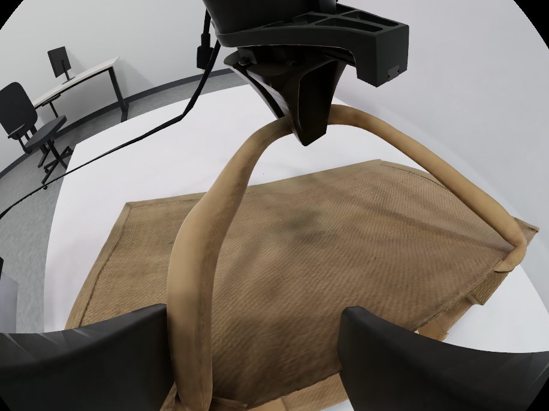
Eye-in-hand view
- Taking pixel (458, 270) as the closer one, how much farther is pixel (296, 410)? (in cm) Leave out the unit.
= 3.4
- whats closer to the camera pixel (155, 256) or pixel (442, 267)
= pixel (442, 267)
- Say the depth of pixel (82, 228). (in cm) Leave out the unit.
= 23.8
- Say the depth of pixel (223, 113). (in cm) Leave out the unit.
= 43.5
- Estimate the real-world distance between pixel (155, 256) and pixel (458, 270). (in cm) Leave out the unit.
= 21.3
- What's the depth to pixel (238, 232)? (in cm) Leave out the unit.
= 20.3
